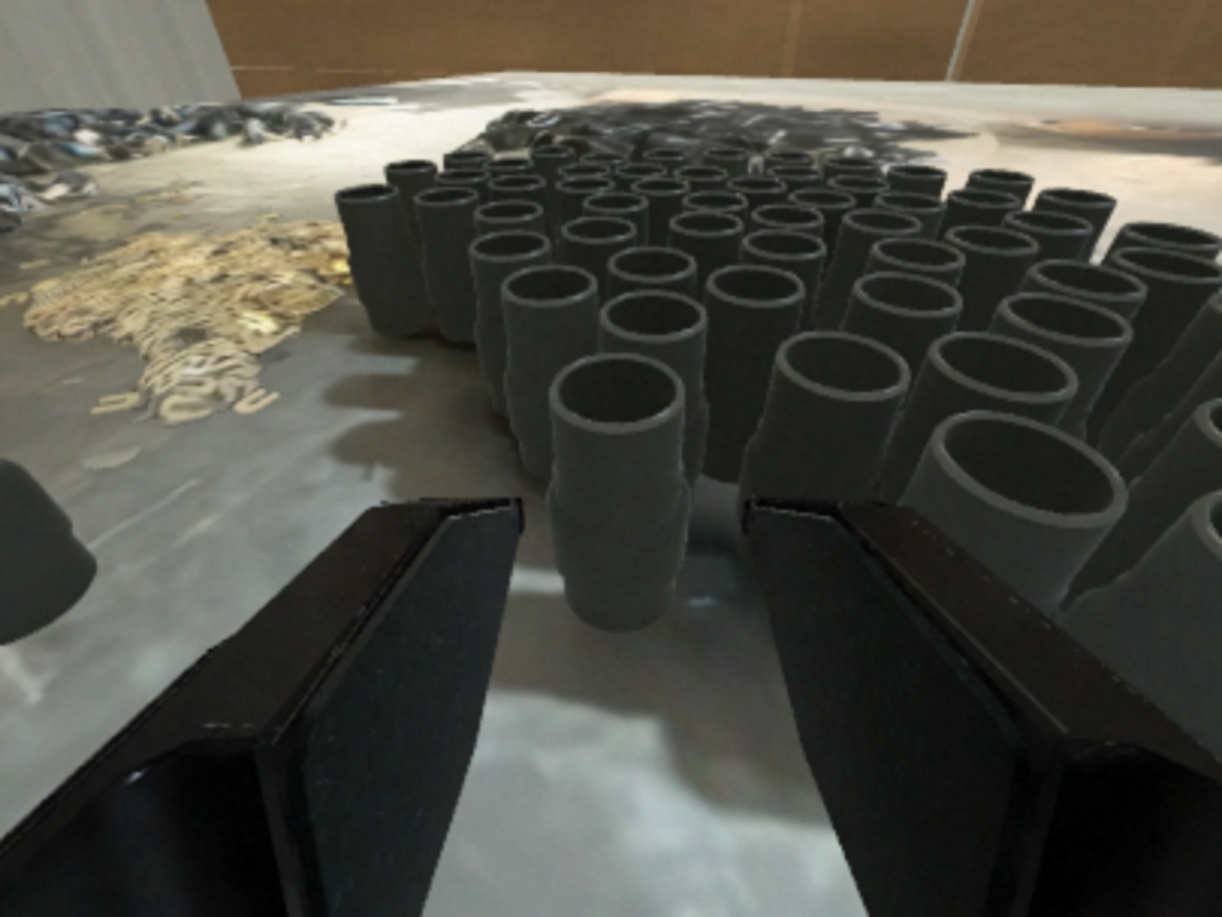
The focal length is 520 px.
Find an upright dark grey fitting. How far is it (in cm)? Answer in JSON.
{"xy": [399, 285], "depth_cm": 18.7}
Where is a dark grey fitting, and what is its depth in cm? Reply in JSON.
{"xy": [598, 502], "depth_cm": 8.0}
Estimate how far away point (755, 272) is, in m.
0.120
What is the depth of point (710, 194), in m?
0.175
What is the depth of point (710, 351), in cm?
11.6
